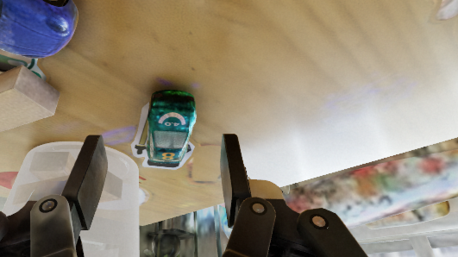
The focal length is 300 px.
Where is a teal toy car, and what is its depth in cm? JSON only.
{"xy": [170, 126], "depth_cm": 16.2}
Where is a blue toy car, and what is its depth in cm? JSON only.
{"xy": [35, 20], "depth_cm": 9.7}
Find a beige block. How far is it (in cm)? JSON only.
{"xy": [15, 103], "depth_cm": 14.3}
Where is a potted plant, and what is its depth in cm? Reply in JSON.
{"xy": [172, 242], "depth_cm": 170.2}
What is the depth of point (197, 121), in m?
0.19
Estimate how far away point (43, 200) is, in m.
0.10
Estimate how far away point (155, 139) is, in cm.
17.0
